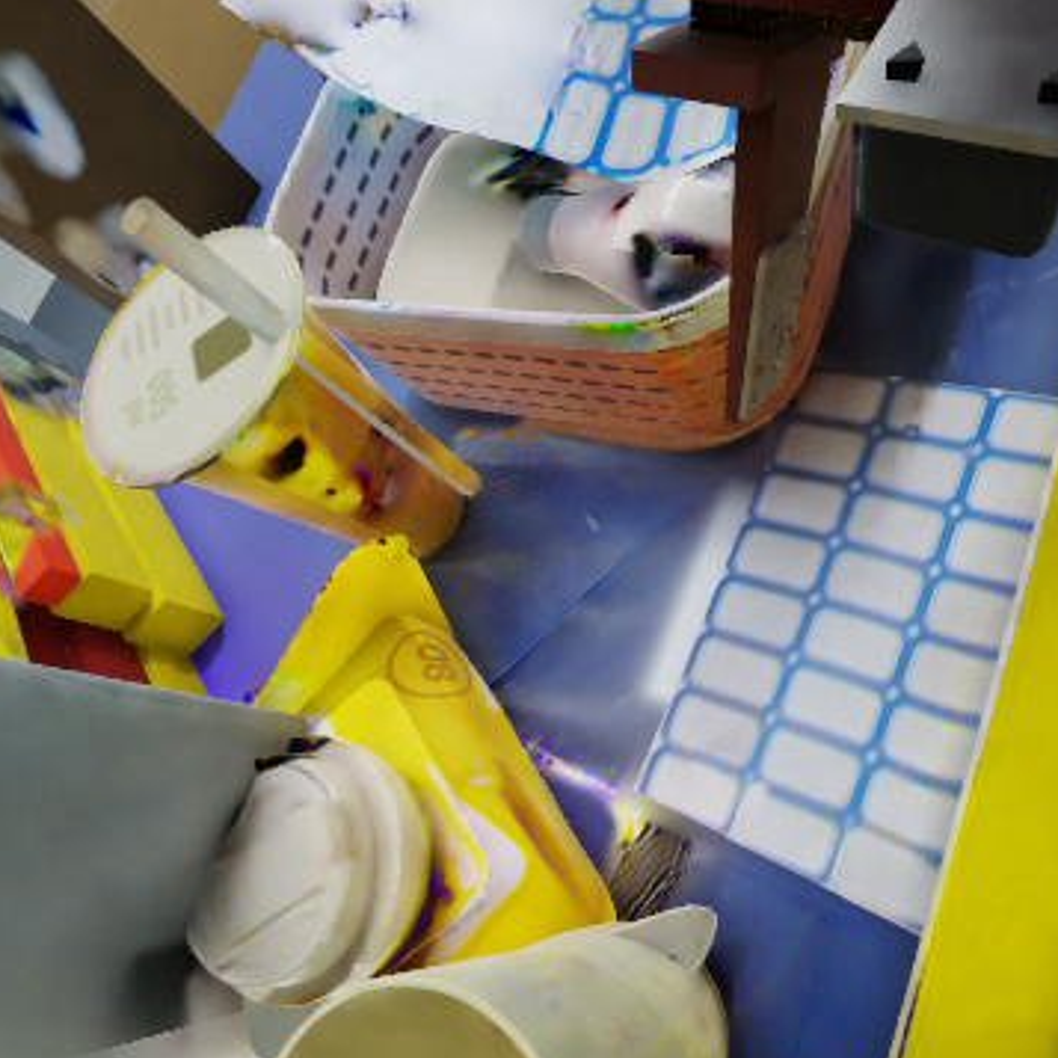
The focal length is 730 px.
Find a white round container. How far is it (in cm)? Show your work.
Location: (300, 834)
Edges: (228, 836), (411, 918)
Span in the image = √((411 − 228)² + (918 − 836)²) = 201 px
Real span ≈ 7.1 cm
Distance = focal length × real span ÷ span in the image = 730 × 7.1 ÷ 201 = 25.8 cm
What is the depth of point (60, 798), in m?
0.20
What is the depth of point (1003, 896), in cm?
19.6
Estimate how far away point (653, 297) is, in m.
0.23
